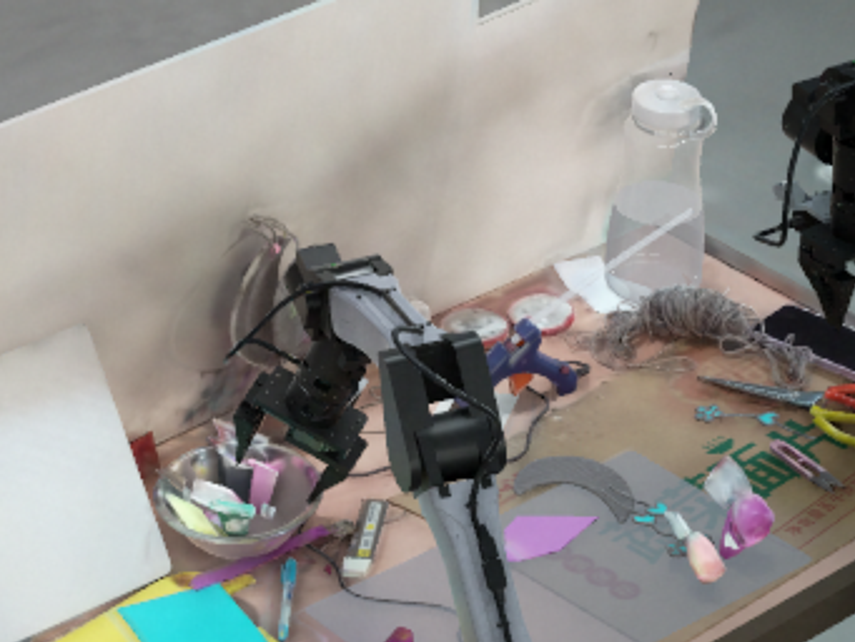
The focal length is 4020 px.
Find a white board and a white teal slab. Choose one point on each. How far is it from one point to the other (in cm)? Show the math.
White board: at (13, 545), depth ≈ 382.4 cm
White teal slab: at (224, 497), depth ≈ 395.3 cm
Difference in the image plane ≈ 20.2 cm
Depth difference = 395.3 - 382.4 = 12.9 cm
Straight-line distance = sqrt(difference in the image plane^2 + depth difference^2) = sqrt(20.2^2 + 12.9^2) = 24.0 cm
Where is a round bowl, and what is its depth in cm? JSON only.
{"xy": [289, 507], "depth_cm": 398.6}
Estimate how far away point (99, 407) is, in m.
3.898
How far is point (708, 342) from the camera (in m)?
4.242
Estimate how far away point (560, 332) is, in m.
4.264
